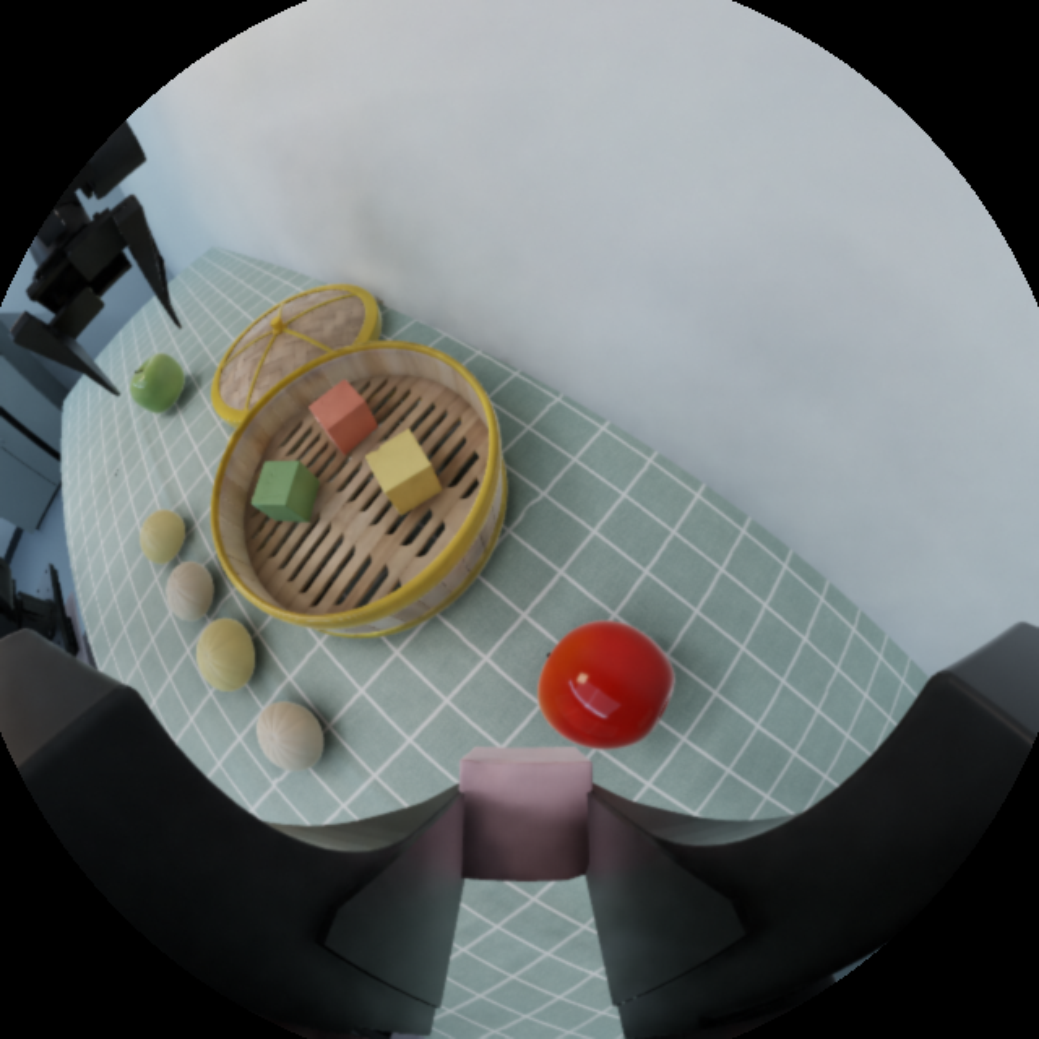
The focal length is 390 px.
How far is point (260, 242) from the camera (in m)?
0.428
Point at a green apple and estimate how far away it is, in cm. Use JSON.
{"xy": [158, 374], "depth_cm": 29.9}
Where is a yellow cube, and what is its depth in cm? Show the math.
Location: (408, 487)
Opposite edges: (381, 486), (426, 459)
Span in the image = √((426 − 381)² + (486 − 459)²) = 52 px
Physical span ≈ 3.2 cm
Depth = focal length × physical span ÷ span in the image = 390 × 3.2 ÷ 52 = 24.0 cm
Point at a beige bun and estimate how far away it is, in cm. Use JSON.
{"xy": [301, 737], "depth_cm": 19.3}
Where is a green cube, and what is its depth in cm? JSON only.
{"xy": [284, 497], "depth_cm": 22.3}
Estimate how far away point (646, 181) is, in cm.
12.9
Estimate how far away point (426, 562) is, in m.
0.240
